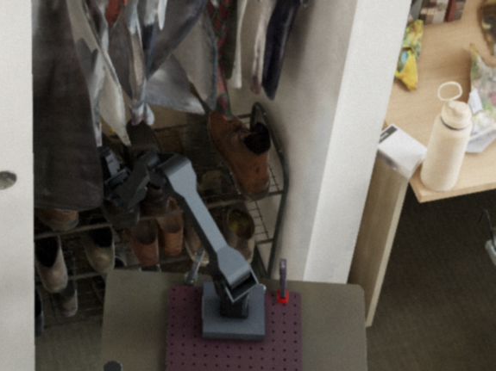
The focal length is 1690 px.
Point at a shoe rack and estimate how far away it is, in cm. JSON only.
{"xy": [271, 257], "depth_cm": 459.9}
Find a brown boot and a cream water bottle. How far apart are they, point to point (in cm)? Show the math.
Brown boot: pixel (229, 136), depth: about 438.0 cm
Cream water bottle: pixel (441, 147), depth: about 399.7 cm
Gap across the image: about 49.0 cm
Depth gap = 438.0 - 399.7 = 38.3 cm
Total distance = sqrt(gap across the image^2 + depth gap^2) = sqrt(49.0^2 + 38.3^2) = 62.2 cm
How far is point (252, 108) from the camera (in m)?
4.534
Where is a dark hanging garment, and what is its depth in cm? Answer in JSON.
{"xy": [275, 32], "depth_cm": 397.2}
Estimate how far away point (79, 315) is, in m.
4.761
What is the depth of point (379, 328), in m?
4.787
